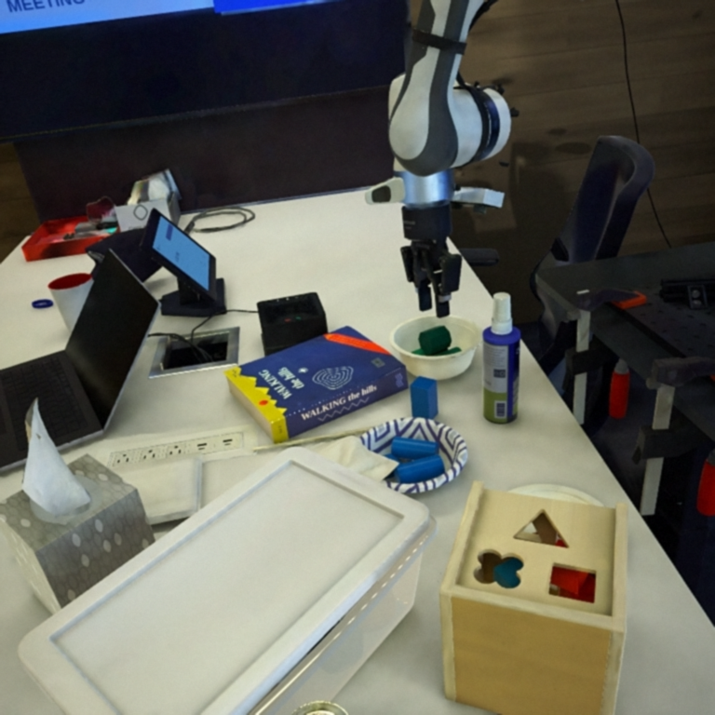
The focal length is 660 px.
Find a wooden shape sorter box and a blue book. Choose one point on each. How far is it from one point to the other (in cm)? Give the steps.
Wooden shape sorter box: pixel (524, 655), depth ≈ 53.0 cm
Blue book: pixel (319, 378), depth ≈ 103.2 cm
Difference across the image ≈ 28.4 cm
Depth difference = 103.2 − 53.0 = 50.2 cm
Total distance = √(difference across the image² + depth difference²) = √(28.4² + 50.2²) = 57.7 cm
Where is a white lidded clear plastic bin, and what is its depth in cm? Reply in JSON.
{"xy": [383, 609], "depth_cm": 61.7}
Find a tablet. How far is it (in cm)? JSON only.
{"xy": [168, 240], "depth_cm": 137.1}
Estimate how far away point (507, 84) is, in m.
2.35
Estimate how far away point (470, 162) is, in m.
0.86
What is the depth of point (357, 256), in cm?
160.7
